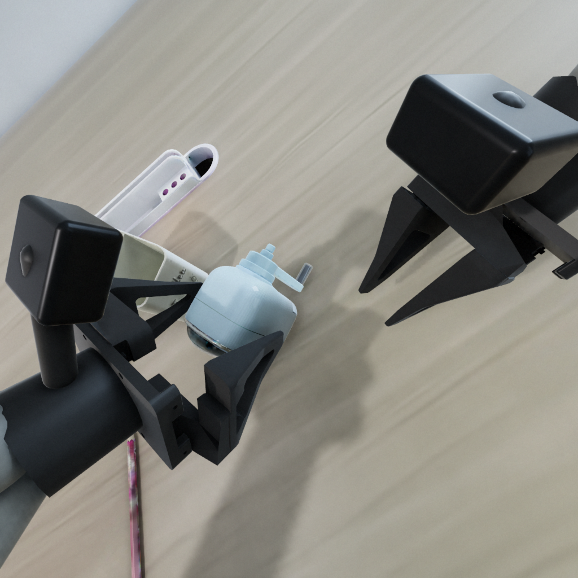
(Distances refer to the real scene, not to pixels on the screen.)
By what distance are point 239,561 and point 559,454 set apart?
25.0 cm

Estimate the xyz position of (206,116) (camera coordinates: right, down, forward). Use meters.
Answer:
(-0.125, -0.263, 0.428)

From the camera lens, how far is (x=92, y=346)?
0.515ft

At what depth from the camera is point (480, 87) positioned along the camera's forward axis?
0.085 metres

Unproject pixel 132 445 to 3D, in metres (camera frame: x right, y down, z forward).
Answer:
(-0.164, 0.165, 0.296)

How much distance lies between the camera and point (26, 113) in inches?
27.68

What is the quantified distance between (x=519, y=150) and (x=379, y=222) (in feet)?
0.695

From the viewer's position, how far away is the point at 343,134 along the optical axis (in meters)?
0.323

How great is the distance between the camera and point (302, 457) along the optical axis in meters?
0.237

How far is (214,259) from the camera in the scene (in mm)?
338

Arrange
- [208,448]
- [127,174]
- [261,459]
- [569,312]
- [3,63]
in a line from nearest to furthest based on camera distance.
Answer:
[208,448], [569,312], [261,459], [127,174], [3,63]

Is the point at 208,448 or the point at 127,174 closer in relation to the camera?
the point at 208,448

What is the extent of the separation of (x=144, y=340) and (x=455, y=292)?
0.177 metres

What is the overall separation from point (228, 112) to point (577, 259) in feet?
1.432

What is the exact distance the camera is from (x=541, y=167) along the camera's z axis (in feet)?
0.257

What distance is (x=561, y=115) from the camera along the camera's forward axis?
84mm

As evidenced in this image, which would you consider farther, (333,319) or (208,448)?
(333,319)
